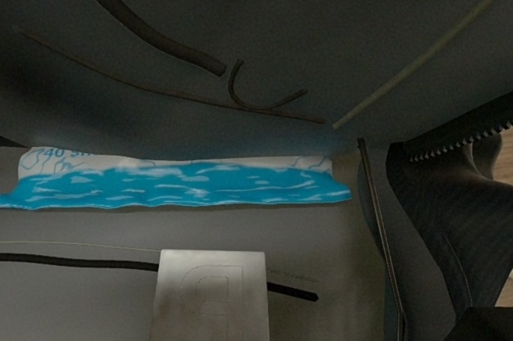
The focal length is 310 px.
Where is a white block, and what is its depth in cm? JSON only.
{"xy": [230, 322], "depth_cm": 13.6}
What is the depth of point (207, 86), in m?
0.133
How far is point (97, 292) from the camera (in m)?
0.181
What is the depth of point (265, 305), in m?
0.141
